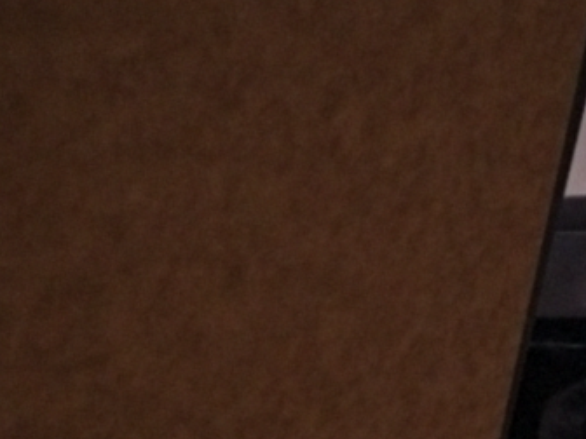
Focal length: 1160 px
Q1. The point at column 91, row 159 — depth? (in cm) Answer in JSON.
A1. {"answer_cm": 17.3}

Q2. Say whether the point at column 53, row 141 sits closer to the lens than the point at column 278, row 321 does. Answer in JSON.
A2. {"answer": true}

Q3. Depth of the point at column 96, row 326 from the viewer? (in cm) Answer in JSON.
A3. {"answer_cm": 18.8}

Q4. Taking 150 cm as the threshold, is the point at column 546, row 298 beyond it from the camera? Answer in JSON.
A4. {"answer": false}

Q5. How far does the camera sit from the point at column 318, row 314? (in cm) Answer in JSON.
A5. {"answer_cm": 23.1}

